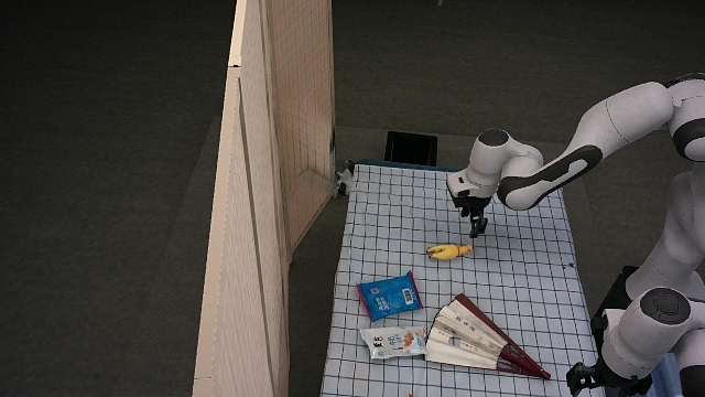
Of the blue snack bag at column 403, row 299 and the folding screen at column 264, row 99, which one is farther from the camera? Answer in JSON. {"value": "blue snack bag"}
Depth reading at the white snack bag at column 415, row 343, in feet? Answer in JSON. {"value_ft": 5.1}
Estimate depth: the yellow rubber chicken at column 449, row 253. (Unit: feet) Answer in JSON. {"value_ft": 5.9}
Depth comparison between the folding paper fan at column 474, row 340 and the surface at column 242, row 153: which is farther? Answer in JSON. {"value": "folding paper fan at column 474, row 340"}
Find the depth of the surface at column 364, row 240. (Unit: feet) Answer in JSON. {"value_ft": 6.1}
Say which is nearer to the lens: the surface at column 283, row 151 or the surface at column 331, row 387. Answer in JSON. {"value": "surface at column 331, row 387"}
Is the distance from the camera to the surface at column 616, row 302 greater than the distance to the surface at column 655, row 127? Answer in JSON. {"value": true}
